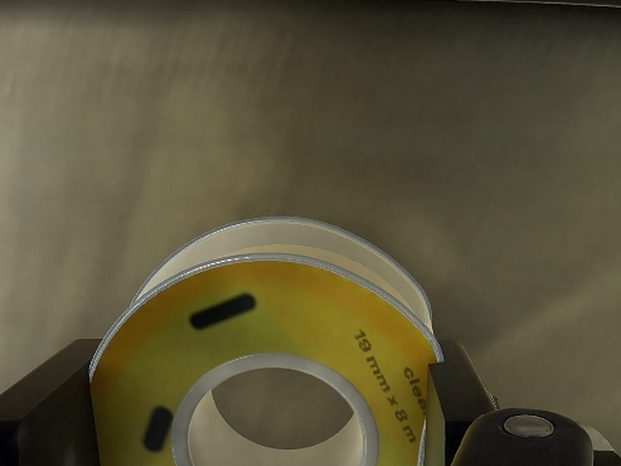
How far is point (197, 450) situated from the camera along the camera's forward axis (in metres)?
0.112

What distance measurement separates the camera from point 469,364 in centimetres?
10.1

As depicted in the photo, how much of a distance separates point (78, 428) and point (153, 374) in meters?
0.012

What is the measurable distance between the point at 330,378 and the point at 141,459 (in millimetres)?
30

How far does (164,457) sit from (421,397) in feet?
0.123

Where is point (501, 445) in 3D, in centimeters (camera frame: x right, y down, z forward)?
(1.7, 1.9, 6.7)

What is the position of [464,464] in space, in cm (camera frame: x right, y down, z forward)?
(1.3, 2.0, 6.3)

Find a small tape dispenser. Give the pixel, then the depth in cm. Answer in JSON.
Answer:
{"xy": [146, 387], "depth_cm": 10.4}

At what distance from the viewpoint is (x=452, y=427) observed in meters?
0.080

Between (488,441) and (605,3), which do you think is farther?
(605,3)

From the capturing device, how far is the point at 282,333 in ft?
0.331

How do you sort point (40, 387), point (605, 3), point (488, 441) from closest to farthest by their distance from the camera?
1. point (488, 441)
2. point (40, 387)
3. point (605, 3)

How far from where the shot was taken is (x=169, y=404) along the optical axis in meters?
0.105

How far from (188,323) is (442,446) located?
0.038 metres

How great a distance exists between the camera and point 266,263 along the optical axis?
0.098 metres

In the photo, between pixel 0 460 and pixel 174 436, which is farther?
pixel 174 436

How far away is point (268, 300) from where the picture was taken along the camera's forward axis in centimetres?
10.0

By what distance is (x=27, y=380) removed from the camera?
9.6 centimetres
